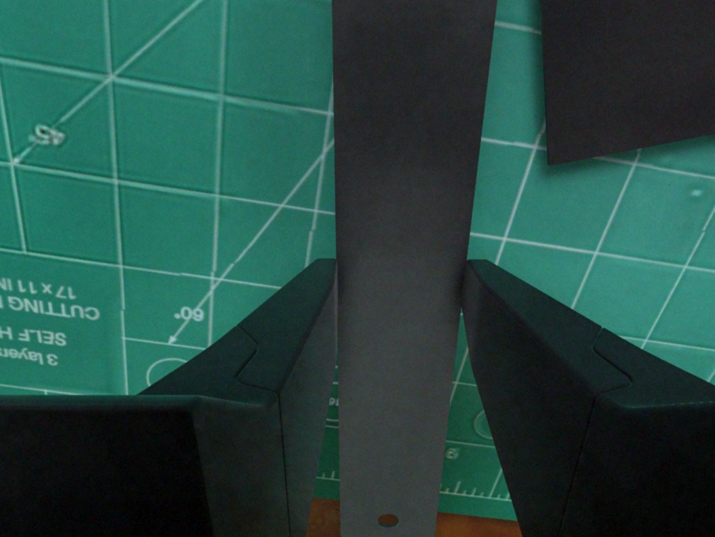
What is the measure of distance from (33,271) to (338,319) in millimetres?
95

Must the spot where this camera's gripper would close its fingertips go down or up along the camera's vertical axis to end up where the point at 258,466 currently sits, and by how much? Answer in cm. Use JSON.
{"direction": "down", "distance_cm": 1.6}

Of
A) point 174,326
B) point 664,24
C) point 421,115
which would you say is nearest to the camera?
point 421,115

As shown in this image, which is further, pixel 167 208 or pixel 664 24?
pixel 167 208

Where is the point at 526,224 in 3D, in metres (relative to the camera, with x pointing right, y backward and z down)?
(0.044, -0.147, -0.011)

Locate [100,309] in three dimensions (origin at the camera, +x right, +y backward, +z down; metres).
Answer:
(-0.074, -0.162, 0.012)

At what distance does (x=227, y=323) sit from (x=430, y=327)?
2.81 inches

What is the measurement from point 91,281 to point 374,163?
3.91 inches

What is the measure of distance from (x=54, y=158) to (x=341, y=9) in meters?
0.090

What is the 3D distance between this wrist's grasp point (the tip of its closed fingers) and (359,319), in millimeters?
10

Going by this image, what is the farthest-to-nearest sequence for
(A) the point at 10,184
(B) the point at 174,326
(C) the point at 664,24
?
(B) the point at 174,326, (A) the point at 10,184, (C) the point at 664,24

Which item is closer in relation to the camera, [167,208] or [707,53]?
[707,53]

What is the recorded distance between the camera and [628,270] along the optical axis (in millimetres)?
154

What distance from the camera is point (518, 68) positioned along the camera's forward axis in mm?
127

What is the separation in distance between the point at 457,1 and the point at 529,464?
70 millimetres

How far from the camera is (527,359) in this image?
7.9cm

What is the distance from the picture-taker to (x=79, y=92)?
131mm

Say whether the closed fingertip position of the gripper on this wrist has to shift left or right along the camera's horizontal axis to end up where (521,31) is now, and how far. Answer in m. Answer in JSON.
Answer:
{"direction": "right", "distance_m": 0.029}

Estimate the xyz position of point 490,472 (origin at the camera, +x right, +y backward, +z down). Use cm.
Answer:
(4.6, -19.5, 7.1)

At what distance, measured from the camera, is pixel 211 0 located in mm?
121

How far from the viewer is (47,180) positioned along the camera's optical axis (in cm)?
14.2

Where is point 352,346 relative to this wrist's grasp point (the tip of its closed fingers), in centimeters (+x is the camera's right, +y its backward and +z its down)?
(-0.8, -0.7, 1.4)

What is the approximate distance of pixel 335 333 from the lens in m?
0.101

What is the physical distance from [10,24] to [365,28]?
0.087 m

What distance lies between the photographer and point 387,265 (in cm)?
11.0

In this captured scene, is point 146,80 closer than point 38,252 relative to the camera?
Yes

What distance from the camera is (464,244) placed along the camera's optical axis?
107 millimetres
